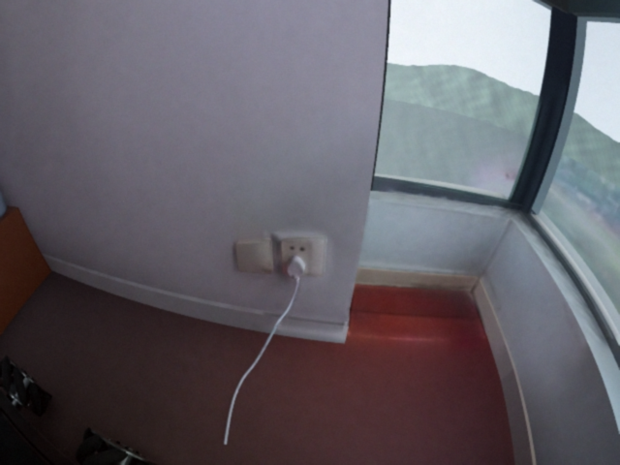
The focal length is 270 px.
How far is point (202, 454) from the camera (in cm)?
37.1
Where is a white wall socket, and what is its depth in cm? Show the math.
Position in the image: (295, 265)
Opposite edges: (280, 258), (325, 258)
Apparent size = 325 - 280 = 45 px
Actual size ≈ 7.8 cm
Distance from the camera = focal length · actual size / apparent size = 270 · 7.8 / 45 = 46.8 cm
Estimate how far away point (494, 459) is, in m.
0.33
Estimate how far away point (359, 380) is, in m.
0.53
